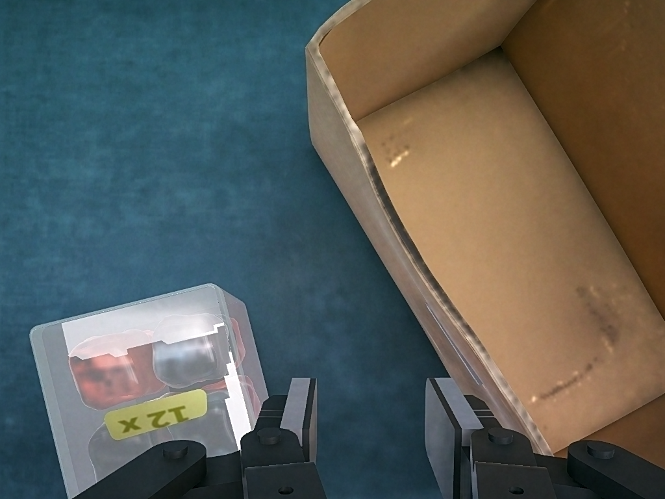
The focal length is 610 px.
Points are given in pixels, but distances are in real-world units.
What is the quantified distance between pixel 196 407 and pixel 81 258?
0.158 metres

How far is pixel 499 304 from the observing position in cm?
35.2

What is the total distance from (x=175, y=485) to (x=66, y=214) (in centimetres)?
28.3

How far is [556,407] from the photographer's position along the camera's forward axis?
0.350 metres

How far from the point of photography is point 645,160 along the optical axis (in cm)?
29.0

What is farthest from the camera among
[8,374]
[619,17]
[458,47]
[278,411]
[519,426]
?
[8,374]

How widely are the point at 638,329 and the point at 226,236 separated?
24.4 centimetres

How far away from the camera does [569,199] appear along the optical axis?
1.168ft

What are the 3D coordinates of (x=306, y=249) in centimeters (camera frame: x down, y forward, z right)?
(0.0, 35.8, -1.5)

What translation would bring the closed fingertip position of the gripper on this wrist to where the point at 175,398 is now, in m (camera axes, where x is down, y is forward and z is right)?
(0.012, 0.074, -0.073)

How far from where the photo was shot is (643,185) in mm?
302

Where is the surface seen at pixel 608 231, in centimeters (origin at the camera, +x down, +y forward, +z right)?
(-1.0, 35.5, 16.0)

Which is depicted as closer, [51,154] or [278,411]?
[278,411]

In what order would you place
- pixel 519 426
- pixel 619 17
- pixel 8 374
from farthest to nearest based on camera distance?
pixel 8 374
pixel 619 17
pixel 519 426

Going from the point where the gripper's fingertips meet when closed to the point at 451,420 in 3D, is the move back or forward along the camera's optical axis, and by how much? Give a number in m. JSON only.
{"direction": "back", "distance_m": 0.027}

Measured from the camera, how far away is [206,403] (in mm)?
241

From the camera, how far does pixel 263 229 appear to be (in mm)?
358

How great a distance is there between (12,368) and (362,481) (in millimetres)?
212

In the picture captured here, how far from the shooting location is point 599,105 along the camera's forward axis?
301mm

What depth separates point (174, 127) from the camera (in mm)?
361

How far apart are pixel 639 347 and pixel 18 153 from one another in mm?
377

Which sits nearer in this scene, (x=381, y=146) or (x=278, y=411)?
(x=278, y=411)

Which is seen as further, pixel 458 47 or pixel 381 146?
pixel 381 146

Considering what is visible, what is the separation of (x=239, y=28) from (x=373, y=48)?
149 millimetres

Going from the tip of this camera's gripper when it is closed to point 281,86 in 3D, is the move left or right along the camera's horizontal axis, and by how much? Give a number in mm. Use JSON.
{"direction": "left", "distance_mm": 41}

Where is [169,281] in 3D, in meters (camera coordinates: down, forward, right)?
(0.019, 0.356, -0.095)

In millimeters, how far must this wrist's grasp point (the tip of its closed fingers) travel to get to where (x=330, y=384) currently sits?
191
